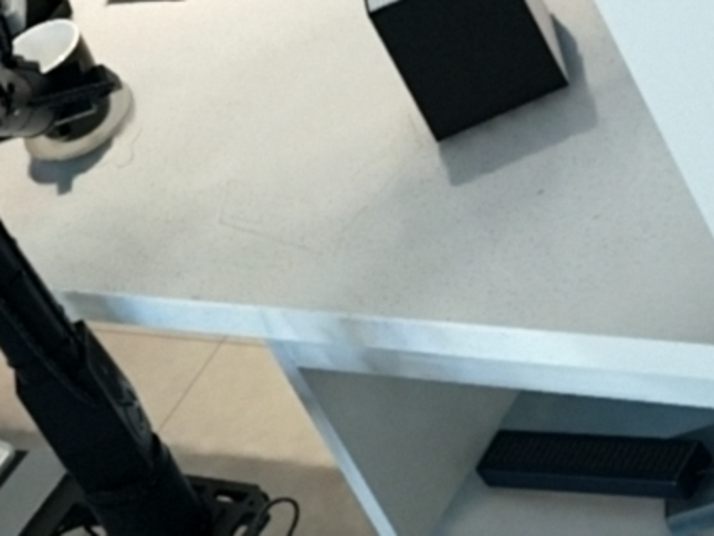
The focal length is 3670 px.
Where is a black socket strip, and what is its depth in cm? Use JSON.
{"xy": [565, 457], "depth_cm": 331.8}
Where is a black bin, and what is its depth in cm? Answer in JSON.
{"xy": [441, 44], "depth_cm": 319.8}
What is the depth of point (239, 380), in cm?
450.7
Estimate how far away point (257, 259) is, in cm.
323.0
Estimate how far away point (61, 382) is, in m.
2.910
